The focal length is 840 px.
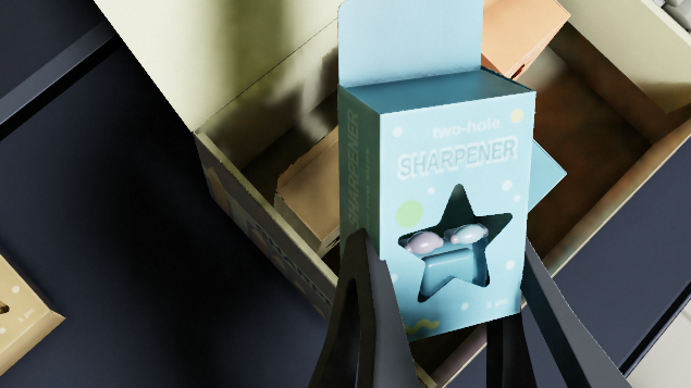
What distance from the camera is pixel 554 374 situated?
17.72 inches

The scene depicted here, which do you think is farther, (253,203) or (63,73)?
(63,73)

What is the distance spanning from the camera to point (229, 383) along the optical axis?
436mm

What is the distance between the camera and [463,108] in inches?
9.32

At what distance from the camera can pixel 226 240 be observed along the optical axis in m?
0.46

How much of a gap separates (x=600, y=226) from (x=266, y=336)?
7.10 inches

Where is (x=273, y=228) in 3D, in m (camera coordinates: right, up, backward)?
(-0.031, -0.015, -0.370)

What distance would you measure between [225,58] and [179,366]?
167mm

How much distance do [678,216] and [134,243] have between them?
0.995 feet

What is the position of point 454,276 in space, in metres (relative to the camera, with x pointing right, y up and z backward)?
(0.034, -0.025, -0.263)

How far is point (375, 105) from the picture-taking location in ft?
0.77

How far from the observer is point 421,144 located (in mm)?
236

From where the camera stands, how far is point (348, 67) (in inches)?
9.94

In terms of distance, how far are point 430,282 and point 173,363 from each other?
0.22m

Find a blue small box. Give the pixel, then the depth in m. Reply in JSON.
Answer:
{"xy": [405, 174], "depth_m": 0.238}

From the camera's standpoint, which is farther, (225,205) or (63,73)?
(63,73)

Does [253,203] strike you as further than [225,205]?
No

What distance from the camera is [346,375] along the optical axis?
0.845 ft
